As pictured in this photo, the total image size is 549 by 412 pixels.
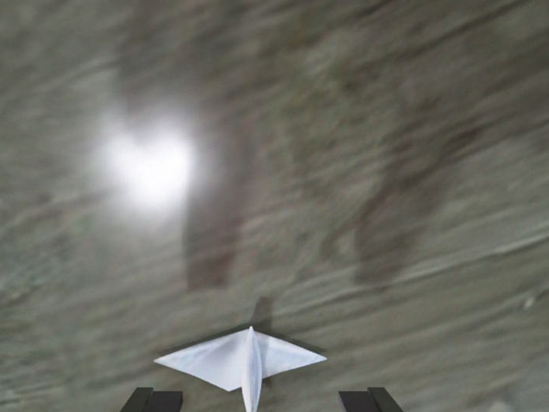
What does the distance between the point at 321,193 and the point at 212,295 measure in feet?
0.17

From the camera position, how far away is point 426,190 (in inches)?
7.19

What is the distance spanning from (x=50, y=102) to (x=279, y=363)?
114 mm

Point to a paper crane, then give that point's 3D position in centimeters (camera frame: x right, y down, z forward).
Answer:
[255, 361], at (-0.6, 4.7, 17.6)

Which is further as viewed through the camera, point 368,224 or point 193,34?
point 368,224

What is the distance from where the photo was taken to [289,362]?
20.3 cm

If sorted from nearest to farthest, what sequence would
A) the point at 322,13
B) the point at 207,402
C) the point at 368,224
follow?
the point at 322,13
the point at 368,224
the point at 207,402

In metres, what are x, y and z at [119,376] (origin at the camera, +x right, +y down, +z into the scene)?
(-0.056, 0.062, 0.206)

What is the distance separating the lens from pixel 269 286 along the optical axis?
194 millimetres

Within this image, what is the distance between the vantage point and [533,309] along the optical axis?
202mm

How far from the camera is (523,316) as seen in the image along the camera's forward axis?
20.3 cm

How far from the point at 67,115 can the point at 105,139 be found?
1.2 centimetres

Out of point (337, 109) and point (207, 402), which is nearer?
point (337, 109)

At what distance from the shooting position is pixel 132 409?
0.13m

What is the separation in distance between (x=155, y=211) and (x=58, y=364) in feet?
0.23

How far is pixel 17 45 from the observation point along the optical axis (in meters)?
0.16

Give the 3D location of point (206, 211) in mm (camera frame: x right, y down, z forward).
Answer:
(-21, 2, 182)

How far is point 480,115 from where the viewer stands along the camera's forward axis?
174 millimetres
